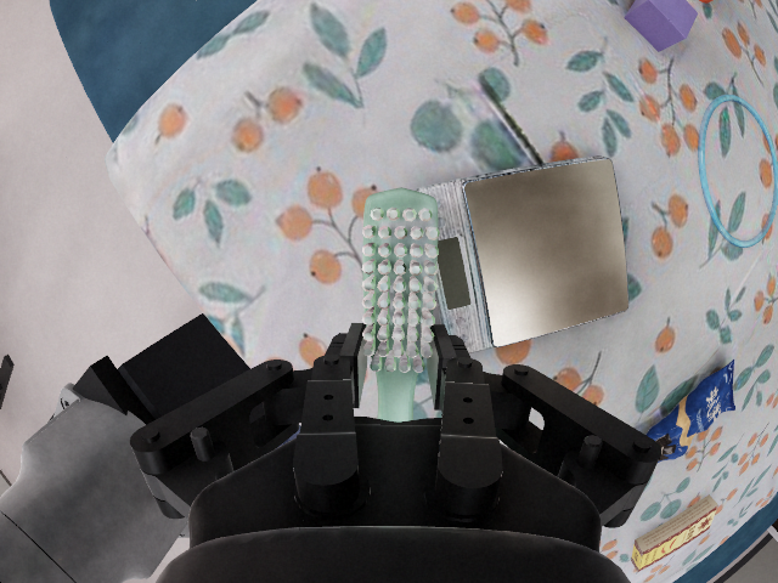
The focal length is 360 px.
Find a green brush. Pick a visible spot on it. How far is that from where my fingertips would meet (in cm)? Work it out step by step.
Where the fingertips would meet: pixel (397, 350), depth ≈ 15.5 cm
Green brush: pixel (413, 241), depth ≈ 14.6 cm
Ahead = object depth − fingertip depth = 14.6 − 15.5 = -0.9 cm
Right of the fingertips ≈ 0.6 cm
Down from the fingertips ≈ -4.6 cm
Straight-line distance = √(ahead² + right² + down²) = √((-0.9)² + 0.6² + (-4.6)²) = 4.7 cm
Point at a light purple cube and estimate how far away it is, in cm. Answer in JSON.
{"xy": [667, 16], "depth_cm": 13.6}
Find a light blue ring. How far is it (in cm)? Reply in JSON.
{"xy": [756, 117], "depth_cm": 17.0}
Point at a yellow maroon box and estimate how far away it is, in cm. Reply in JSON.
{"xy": [652, 543], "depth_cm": 26.4}
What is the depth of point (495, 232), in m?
0.193
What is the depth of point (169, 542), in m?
0.215
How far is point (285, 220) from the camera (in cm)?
20.9
